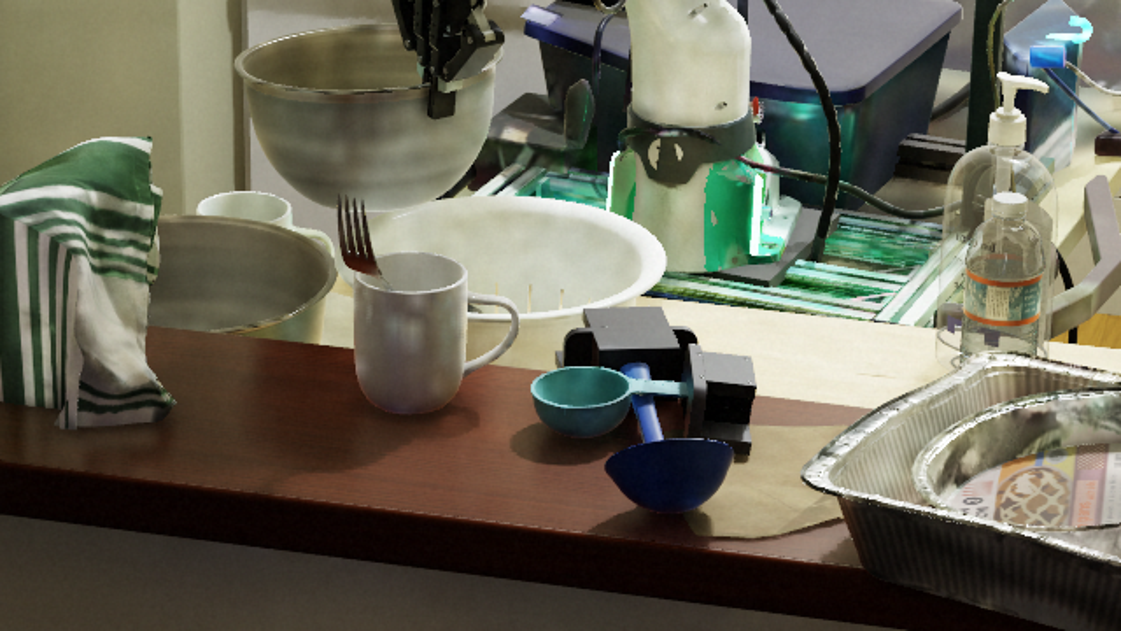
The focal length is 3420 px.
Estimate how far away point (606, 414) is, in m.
2.402
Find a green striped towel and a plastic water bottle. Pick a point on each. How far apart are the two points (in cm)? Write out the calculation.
Green striped towel: pixel (88, 267), depth ~ 241.0 cm
Plastic water bottle: pixel (1008, 288), depth ~ 276.9 cm
Offset across the image ~ 69.5 cm
Depth offset = 276.9 - 241.0 = 35.9 cm
Straight-line distance = sqrt(offset across the image**2 + depth offset**2) = sqrt(69.5**2 + 35.9**2) = 78.2 cm
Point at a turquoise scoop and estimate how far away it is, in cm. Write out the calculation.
Position in the image: (592, 405)
Opposite edges: (534, 380), (752, 403)
Size in the image = sqrt((752 - 534)**2 + (403 - 380)**2) = 219 px
True size ~ 15.8 cm
Depth = focal length * true size / size in the image = 3420 * 15.8 / 219 = 246.7 cm
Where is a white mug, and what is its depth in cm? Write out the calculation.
Position in the image: (393, 346)
Opposite edges: (353, 332), (518, 332)
Size in the image = 518 - 353 = 165 px
True size ~ 11.9 cm
Depth = focal length * true size / size in the image = 3420 * 11.9 / 165 = 246.7 cm
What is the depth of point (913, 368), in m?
2.945
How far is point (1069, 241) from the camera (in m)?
3.436
